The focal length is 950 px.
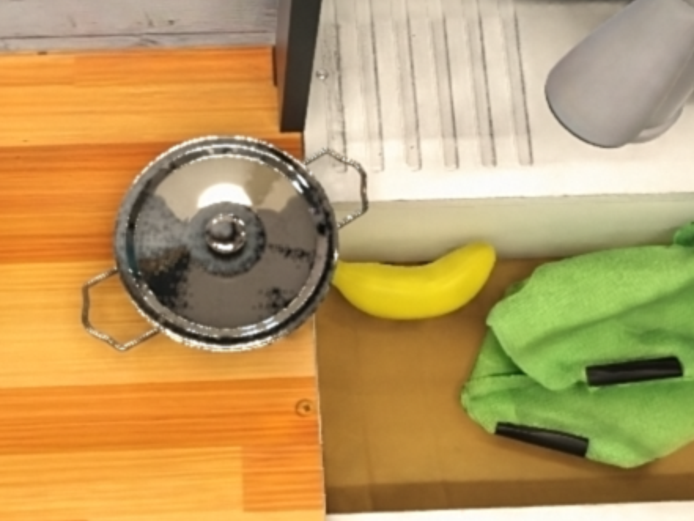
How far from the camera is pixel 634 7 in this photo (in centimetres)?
31.4

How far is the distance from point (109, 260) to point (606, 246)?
0.960 feet

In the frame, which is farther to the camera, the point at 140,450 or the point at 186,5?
the point at 186,5

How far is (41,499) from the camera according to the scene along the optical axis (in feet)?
1.322

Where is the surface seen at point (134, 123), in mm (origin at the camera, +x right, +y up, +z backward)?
(-105, 67, -463)

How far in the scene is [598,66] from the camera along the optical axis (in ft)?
1.059

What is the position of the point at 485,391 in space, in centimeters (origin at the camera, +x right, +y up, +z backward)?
(7.5, -7.2, -52.5)

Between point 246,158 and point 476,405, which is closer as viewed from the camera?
point 246,158

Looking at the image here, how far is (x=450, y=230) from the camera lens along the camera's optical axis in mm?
521

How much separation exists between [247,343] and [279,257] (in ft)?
0.137

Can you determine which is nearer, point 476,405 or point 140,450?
point 140,450

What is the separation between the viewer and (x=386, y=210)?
1.586ft

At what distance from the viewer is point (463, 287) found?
0.529 m

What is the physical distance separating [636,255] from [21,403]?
32.3 centimetres

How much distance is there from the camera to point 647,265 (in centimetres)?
51.0

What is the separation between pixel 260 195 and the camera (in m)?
0.424

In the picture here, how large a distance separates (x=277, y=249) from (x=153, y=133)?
9.8 centimetres
